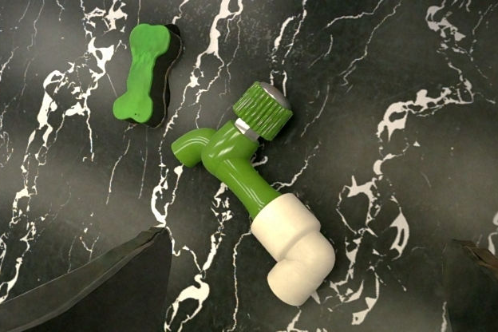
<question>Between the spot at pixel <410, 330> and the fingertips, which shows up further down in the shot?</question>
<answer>the spot at pixel <410, 330></answer>
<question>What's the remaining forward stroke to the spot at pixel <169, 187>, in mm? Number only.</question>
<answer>136</answer>
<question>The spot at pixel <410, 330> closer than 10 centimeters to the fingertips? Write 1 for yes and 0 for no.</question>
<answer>0</answer>
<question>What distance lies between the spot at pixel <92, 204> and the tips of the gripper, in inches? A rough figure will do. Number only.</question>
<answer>11</answer>
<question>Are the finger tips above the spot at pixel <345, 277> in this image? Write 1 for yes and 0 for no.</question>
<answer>1</answer>
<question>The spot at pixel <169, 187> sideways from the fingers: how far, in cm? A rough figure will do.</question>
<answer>11 to the left</answer>
